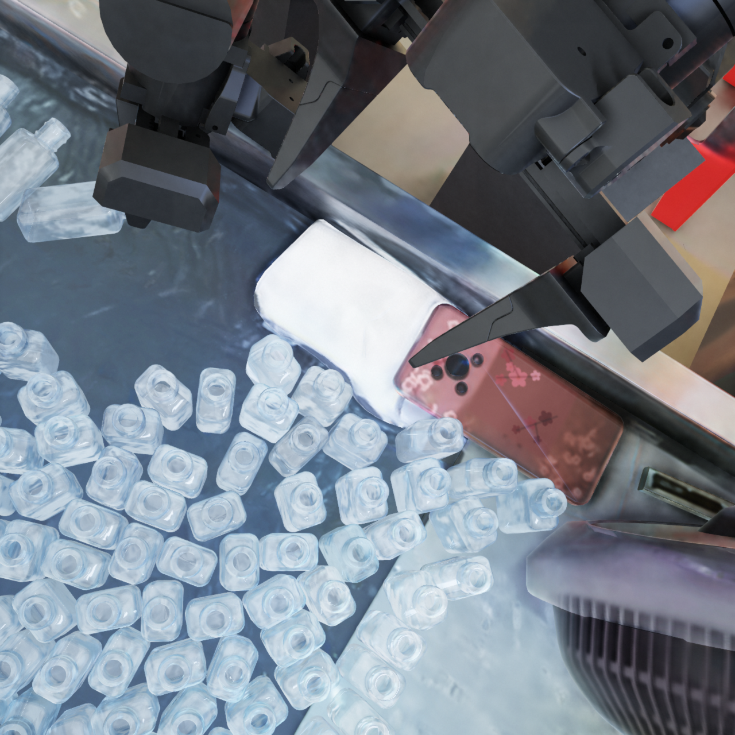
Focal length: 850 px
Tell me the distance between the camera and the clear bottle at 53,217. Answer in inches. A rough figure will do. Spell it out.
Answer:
twenty-one inches
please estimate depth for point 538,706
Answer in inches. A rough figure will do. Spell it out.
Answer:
twenty-four inches
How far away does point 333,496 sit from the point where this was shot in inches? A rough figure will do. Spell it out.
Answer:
twenty-four inches
